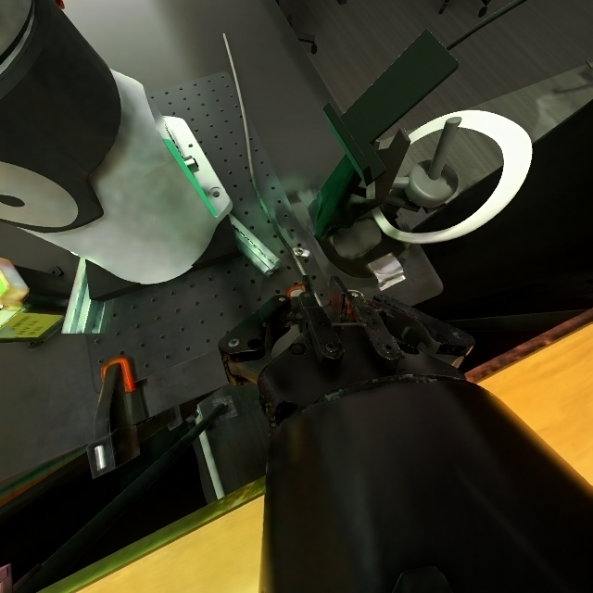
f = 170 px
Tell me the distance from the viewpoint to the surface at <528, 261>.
45.0 centimeters.
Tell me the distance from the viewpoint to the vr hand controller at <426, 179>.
16.1 centimeters.
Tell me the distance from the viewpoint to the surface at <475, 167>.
128.9 centimeters.
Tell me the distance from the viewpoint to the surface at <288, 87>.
31.6 centimeters.
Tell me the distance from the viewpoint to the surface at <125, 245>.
14.3 centimeters.
